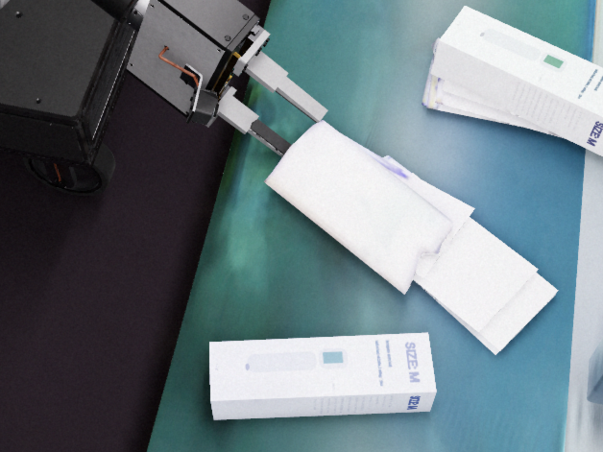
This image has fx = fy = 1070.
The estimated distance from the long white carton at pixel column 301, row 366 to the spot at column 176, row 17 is 30.2 centimetres.
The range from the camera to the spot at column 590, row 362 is 90.2 centimetres.
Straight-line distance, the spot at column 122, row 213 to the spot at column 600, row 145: 101.9 centimetres.
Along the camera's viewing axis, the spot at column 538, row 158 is 100.2 centimetres out.
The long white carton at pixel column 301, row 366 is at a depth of 85.1 centimetres.
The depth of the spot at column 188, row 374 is 89.4 centimetres.
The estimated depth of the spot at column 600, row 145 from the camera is 97.1 centimetres.
